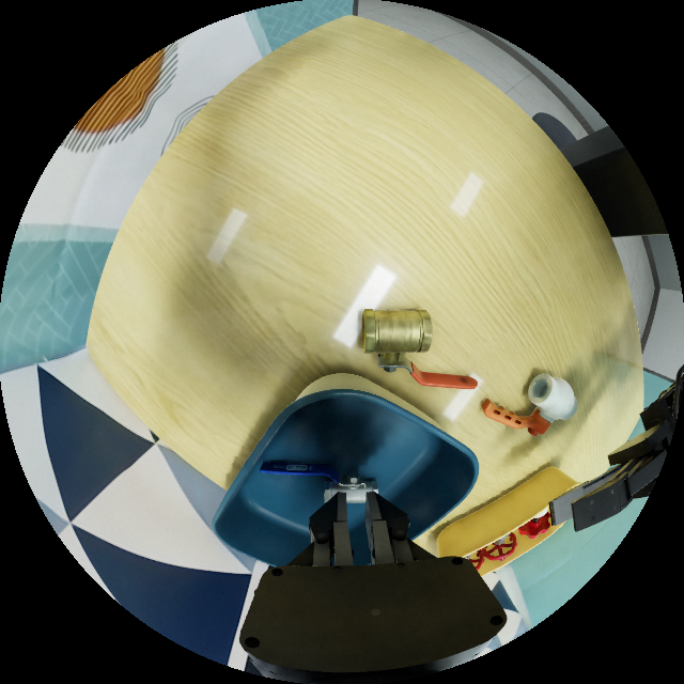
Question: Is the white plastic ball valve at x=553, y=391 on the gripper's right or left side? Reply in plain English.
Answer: Right, I think.

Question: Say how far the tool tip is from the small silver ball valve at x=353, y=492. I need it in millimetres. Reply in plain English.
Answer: The small silver ball valve at x=353, y=492 is 54 millimetres away.

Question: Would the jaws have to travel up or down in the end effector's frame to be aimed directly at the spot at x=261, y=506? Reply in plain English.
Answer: For pointing at the spot at x=261, y=506, the required vertical shift in the gripper's own frame is down.

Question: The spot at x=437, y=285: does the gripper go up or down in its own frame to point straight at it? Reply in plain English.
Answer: To aim directly at the spot at x=437, y=285, the end effector must shift, in its own frame, up.

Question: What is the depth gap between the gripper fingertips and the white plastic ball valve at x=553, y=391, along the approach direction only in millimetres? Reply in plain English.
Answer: 6 millimetres from the fingertips.

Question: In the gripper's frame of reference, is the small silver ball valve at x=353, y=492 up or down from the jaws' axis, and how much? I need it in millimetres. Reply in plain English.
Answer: The up/down move of the end effector in its own frame that lines it up with the small silver ball valve at x=353, y=492 is 15 millimetres down.

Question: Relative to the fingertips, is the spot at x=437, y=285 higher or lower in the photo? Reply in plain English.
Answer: In the photo, the spot at x=437, y=285 appears higher than the fingertips.

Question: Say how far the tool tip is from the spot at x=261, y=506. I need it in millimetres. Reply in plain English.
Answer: I'd put it at 155 millimetres.

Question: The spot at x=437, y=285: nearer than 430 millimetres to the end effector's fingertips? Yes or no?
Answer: yes

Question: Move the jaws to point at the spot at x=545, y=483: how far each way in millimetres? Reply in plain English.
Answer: Approximately 269 millimetres right and 67 millimetres down.

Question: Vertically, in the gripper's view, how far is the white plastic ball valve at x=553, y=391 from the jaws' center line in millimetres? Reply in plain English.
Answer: Estimate: 75 millimetres up.

